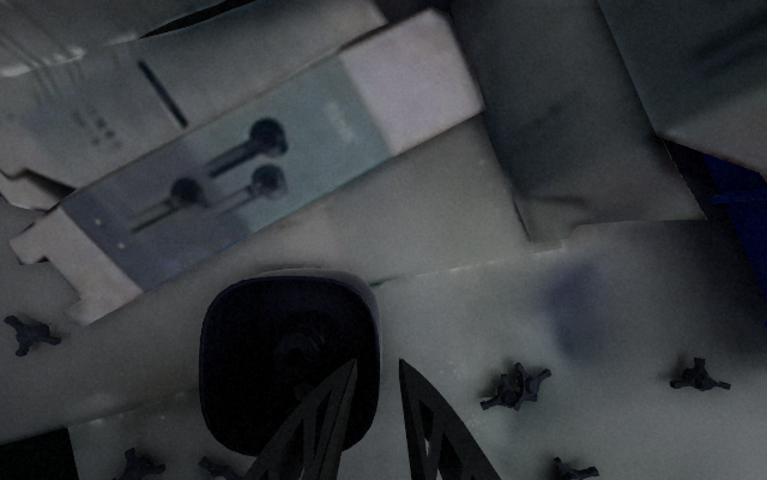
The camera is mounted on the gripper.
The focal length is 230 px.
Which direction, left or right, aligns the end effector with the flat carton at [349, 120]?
Left
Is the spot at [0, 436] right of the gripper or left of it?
Left
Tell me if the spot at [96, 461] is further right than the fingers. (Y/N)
N
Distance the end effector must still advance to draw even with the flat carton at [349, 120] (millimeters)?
Roughly 99 mm
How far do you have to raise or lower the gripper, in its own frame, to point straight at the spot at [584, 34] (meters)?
Up by 0.141 m
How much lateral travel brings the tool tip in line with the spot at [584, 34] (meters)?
Right by 0.099 m
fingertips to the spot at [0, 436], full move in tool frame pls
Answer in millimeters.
Left by 266 mm / down by 94 mm / forward by 20 mm
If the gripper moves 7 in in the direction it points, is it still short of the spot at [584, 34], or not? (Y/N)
N
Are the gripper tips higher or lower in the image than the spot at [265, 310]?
Lower
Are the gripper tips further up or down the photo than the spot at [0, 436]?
Up
